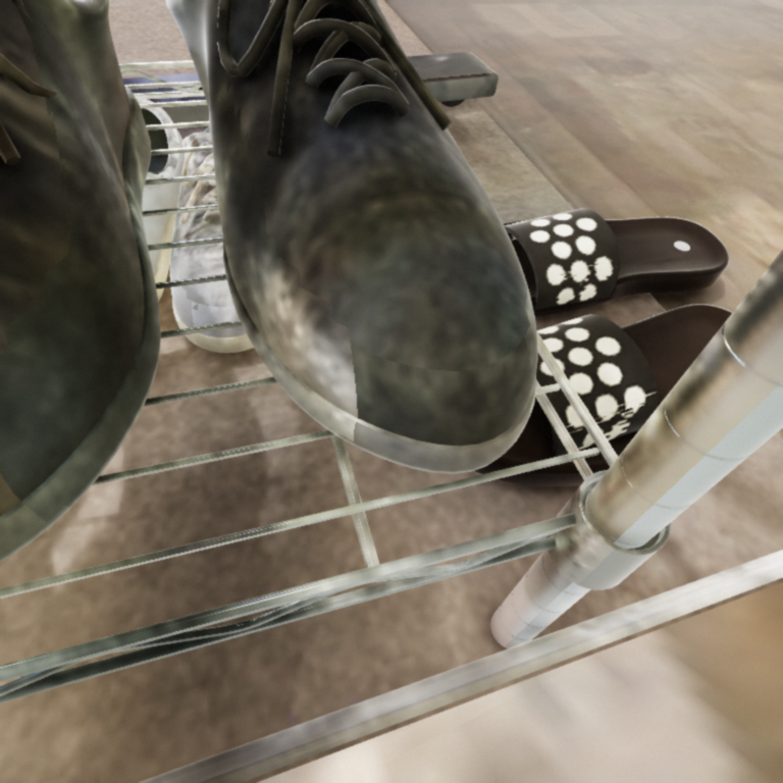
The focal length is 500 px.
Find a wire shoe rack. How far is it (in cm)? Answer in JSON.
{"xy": [699, 412], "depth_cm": 11.1}
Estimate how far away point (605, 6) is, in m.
1.03
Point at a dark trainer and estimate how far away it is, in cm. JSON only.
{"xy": [414, 276], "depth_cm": 13.9}
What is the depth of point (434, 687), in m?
0.21
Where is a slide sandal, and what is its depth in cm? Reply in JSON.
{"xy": [584, 259], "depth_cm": 41.2}
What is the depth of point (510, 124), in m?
0.68
